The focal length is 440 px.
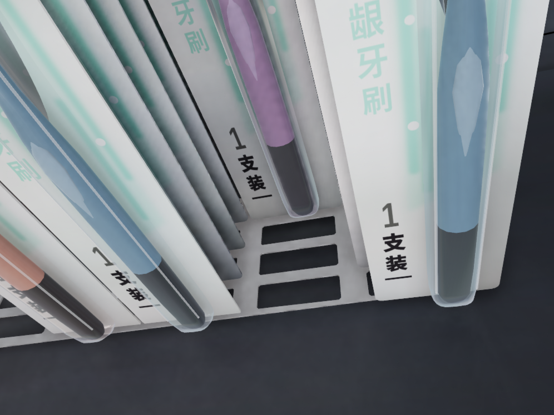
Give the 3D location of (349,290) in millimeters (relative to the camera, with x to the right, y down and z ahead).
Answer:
(34, 39, 206)

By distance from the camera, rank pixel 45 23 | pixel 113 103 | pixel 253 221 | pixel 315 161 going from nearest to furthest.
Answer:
pixel 45 23, pixel 113 103, pixel 315 161, pixel 253 221

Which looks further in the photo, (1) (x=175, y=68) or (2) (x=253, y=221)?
(2) (x=253, y=221)

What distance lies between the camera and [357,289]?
0.205 metres

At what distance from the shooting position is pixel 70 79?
0.121 meters

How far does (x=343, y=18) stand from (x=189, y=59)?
0.091 meters

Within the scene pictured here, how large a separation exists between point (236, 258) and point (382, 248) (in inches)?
3.63

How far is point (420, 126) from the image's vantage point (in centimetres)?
12.8

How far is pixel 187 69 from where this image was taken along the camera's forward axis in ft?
0.598

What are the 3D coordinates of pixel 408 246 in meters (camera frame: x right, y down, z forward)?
(0.051, 0.015, 0.170)

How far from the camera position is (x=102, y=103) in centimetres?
12.7

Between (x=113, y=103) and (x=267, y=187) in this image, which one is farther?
(x=267, y=187)

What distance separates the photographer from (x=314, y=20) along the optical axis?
124mm

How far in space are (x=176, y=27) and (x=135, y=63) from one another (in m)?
0.023

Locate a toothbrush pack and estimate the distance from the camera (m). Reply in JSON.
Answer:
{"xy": [57, 295], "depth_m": 0.188}

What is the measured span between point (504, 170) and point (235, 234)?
13.3cm

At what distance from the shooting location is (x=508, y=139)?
13.1 cm

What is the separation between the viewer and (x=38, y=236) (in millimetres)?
174
